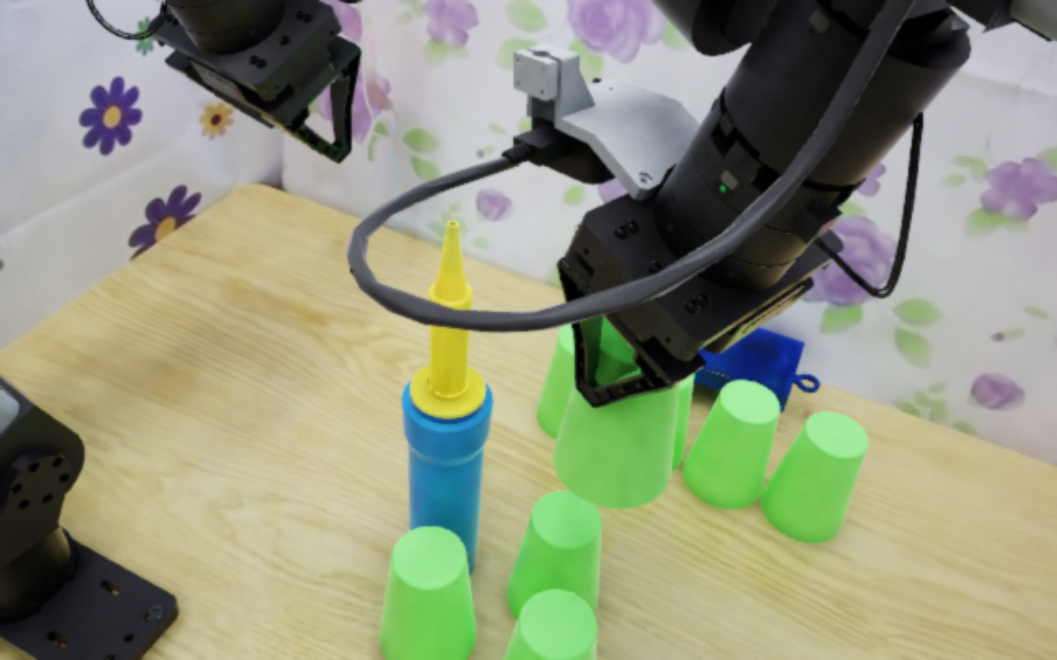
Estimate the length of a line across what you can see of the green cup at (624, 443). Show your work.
Actual size ≈ 5.6 cm
Endpoints: (558, 437), (673, 448)
Apparent size = √((673 - 558)² + (448 - 437)²) = 116 px
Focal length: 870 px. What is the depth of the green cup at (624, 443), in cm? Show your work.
Depth = focal length · actual size / apparent size = 870 · 5.6 / 116 = 42.0 cm
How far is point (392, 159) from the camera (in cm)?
83.0
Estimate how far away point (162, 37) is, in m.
0.502
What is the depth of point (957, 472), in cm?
69.7
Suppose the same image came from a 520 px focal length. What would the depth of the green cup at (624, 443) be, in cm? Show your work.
Depth = focal length · actual size / apparent size = 520 · 5.6 / 116 = 25.1 cm
